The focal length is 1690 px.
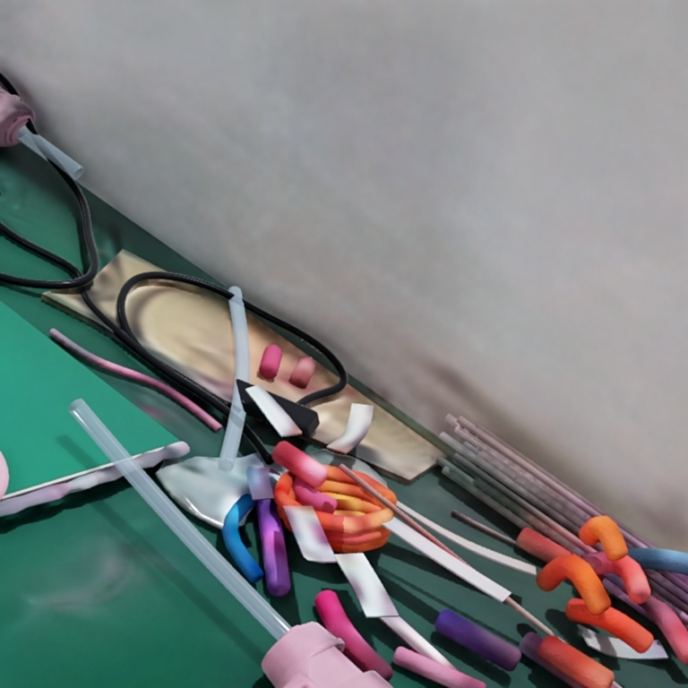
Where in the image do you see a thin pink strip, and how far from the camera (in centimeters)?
[76, 349], 79.7 centimeters

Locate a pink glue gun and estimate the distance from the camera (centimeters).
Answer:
[11, 124], 93.4 centimeters

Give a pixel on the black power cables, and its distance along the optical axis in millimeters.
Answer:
(124, 337), 821 millimeters

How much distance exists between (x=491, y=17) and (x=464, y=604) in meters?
0.28

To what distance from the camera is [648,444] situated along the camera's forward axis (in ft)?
2.66

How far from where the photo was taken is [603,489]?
82.6 centimetres

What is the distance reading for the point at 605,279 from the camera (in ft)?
2.64

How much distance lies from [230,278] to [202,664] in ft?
1.00

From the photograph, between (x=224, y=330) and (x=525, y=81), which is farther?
(x=224, y=330)

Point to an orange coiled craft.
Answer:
[361,531]

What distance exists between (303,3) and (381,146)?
0.273 feet

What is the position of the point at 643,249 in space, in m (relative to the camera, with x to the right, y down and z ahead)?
(0.140, -0.044, 0.791)

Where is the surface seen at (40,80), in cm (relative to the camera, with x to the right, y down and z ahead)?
(-17.0, -14.8, 94.9)

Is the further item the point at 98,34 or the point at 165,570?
the point at 98,34

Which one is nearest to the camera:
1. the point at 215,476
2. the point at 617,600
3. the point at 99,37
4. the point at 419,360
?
the point at 215,476

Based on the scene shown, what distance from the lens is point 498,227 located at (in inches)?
32.53

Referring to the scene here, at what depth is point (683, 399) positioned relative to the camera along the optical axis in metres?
0.80

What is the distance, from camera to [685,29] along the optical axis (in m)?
0.76

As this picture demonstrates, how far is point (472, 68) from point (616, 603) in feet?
0.87

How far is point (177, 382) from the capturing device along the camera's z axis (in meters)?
0.81

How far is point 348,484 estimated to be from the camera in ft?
2.54

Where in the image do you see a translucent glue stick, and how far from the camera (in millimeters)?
[233,430], 776 millimeters
